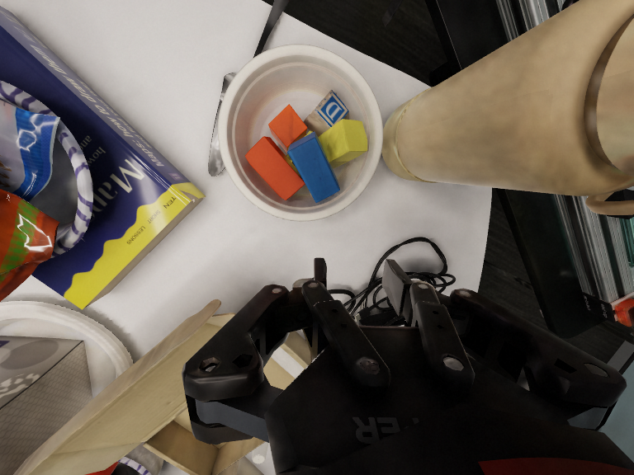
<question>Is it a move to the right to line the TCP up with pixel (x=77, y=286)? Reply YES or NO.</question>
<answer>NO</answer>
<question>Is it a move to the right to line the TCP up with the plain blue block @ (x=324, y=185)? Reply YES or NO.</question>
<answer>NO</answer>
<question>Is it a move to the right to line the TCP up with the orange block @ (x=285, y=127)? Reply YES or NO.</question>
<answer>NO</answer>
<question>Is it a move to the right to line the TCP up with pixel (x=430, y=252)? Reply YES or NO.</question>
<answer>YES</answer>
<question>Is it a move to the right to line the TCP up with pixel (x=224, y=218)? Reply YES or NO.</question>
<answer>NO</answer>
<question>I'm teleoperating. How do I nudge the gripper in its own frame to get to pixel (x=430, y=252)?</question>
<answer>0.137 meters to the right, 0.048 meters down, 0.158 meters forward</answer>
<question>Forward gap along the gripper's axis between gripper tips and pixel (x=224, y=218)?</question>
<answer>0.141 meters</answer>
